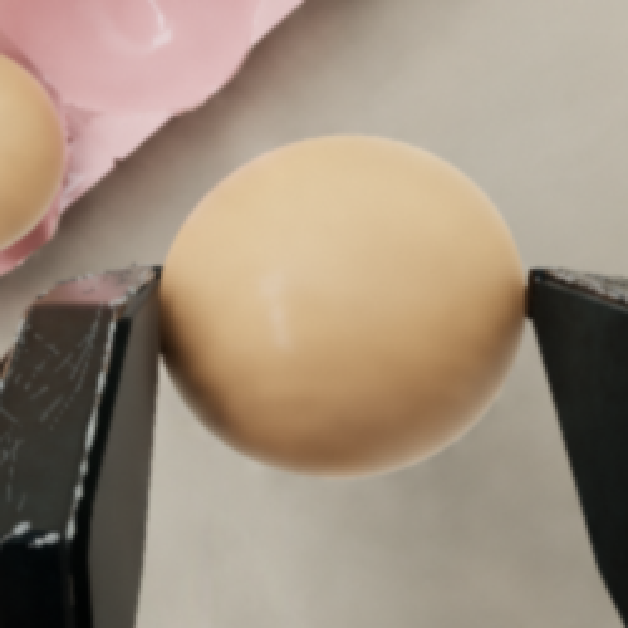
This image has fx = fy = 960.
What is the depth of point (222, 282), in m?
0.092
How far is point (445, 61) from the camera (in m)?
0.204
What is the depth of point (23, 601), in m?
0.056
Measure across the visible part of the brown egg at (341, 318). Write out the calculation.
Physical span ≈ 3.6 cm
Opposite edges: (341, 135), (341, 479)
Span in pixels = 479 − 135 = 344 px
